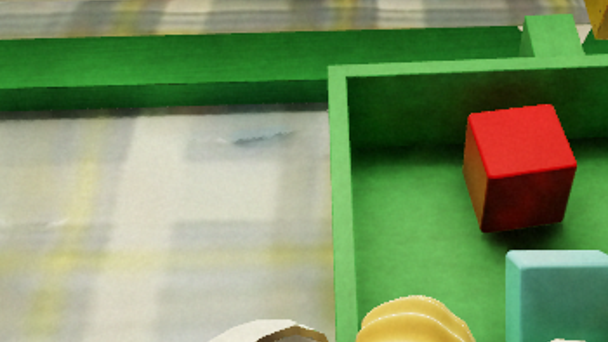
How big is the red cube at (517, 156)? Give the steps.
Real size: about 3.8 cm
Edge pixels: (512, 109), (526, 227)
Size in pixels = sqrt((526 - 512)^2 + (227 - 109)^2) = 119 px
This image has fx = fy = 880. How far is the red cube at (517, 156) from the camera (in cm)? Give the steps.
Distance = focal length * real size / size in pixels = 880 * 3.8 / 119 = 28.1 cm
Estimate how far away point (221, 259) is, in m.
0.289
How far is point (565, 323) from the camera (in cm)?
23.4
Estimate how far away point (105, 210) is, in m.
0.301
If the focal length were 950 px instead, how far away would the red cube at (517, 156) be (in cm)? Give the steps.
Distance = focal length * real size / size in pixels = 950 * 3.8 / 119 = 30.3 cm
